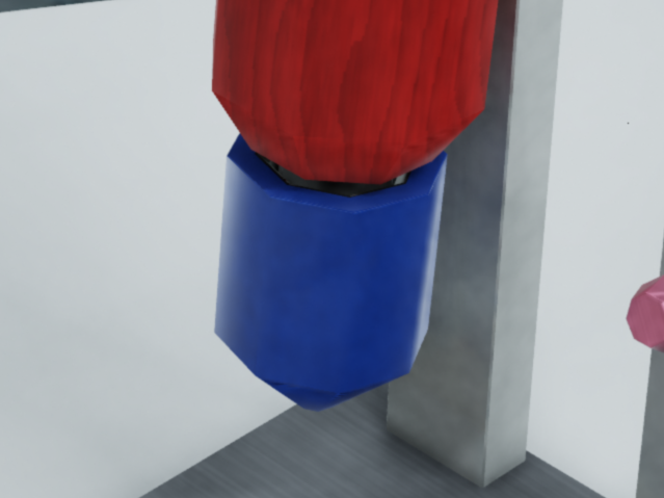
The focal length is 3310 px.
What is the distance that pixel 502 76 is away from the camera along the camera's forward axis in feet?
1.492

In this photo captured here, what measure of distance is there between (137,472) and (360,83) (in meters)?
0.114

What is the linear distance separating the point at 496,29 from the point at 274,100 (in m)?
0.041

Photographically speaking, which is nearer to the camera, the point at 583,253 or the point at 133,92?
the point at 583,253

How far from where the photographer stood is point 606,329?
0.552 metres

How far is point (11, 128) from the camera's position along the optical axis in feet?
1.958

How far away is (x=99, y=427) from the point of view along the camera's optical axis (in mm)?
525

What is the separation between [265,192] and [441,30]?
3.5 cm

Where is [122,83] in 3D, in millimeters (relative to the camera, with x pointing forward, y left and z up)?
(611, 39, 30)

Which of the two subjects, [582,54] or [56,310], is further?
[582,54]

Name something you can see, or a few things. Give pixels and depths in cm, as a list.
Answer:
- cap (353, 269): 44.1 cm

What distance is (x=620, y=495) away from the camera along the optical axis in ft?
1.691

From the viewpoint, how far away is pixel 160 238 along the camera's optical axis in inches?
22.42

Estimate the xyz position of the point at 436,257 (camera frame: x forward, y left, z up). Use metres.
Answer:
(0.480, -0.015, -0.001)

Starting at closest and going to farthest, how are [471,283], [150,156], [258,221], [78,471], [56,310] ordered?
[258,221] < [471,283] < [78,471] < [56,310] < [150,156]

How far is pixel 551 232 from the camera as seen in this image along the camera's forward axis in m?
0.575

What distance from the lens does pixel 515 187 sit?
46.6 centimetres
